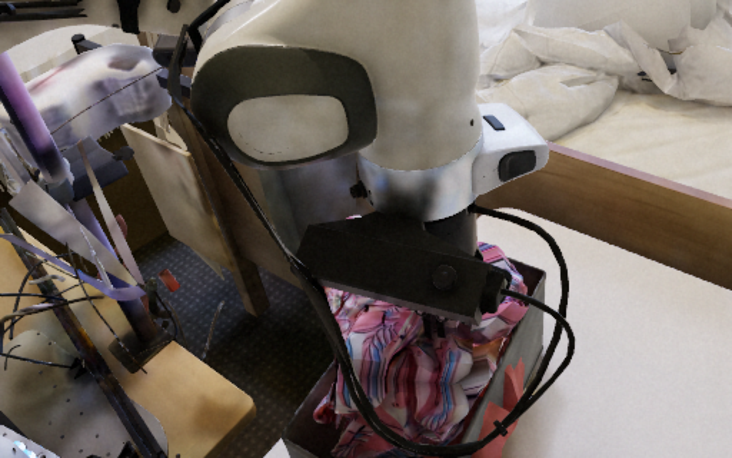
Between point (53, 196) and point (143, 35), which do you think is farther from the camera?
point (143, 35)

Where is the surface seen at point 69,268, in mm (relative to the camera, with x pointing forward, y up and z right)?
(937, -56, -422)

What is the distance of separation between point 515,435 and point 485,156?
0.373 m

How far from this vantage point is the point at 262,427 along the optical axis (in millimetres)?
1781

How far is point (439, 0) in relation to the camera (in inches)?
13.80

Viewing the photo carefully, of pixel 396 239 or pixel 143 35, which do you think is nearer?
pixel 396 239

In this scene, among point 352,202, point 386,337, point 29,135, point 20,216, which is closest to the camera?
point 386,337

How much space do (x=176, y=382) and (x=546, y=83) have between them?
3.215ft

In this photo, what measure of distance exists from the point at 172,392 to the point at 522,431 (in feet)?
1.858

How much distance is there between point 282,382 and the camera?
1875mm

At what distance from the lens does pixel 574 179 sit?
0.931 metres

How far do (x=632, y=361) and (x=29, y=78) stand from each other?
162.9cm

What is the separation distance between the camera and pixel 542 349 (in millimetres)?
751

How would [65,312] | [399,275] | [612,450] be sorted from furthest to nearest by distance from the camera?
[65,312] → [612,450] → [399,275]

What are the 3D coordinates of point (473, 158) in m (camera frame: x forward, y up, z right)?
(0.432, 0.046, 0.071)

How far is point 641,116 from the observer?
150.3cm

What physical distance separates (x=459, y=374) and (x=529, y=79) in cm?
100.1

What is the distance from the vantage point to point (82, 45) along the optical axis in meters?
1.141

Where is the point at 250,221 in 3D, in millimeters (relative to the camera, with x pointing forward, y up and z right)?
(1702, 20, -298)

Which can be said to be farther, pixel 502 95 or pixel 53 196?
pixel 502 95

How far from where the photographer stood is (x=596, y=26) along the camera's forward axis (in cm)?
150.5

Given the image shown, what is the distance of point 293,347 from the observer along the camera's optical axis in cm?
196.1

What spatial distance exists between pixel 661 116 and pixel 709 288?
2.690 ft
